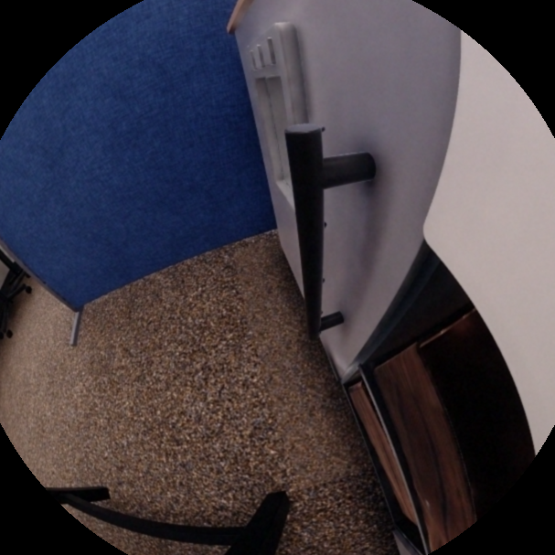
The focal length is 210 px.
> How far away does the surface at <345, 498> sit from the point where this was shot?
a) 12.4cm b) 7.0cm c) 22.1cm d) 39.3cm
c
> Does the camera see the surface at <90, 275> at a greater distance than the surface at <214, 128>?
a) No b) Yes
b
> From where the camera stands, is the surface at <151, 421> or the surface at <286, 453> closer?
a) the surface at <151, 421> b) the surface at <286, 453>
b
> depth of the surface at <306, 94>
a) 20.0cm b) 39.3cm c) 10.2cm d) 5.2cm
c
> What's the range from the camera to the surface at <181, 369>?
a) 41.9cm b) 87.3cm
a
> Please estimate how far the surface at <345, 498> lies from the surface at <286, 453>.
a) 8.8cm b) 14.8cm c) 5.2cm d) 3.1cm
b
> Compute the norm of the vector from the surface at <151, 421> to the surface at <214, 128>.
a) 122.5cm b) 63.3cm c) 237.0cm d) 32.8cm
b
